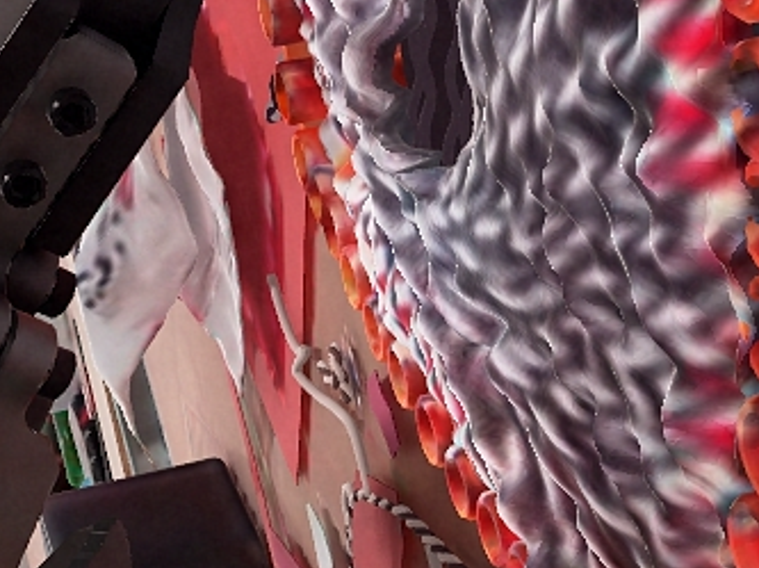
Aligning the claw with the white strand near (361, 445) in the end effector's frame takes 4.3cm to the left and 12.0cm down.
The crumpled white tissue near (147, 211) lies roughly 27.6cm from the fingertips.
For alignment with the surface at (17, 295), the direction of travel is left.
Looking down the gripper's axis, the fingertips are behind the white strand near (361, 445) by 16.3cm.
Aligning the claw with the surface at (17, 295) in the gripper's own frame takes 6.8cm to the left and 3.7cm down.
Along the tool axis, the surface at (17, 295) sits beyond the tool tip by 8.5cm.
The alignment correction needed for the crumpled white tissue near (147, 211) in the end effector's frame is 9.7cm to the left and 11.1cm down.
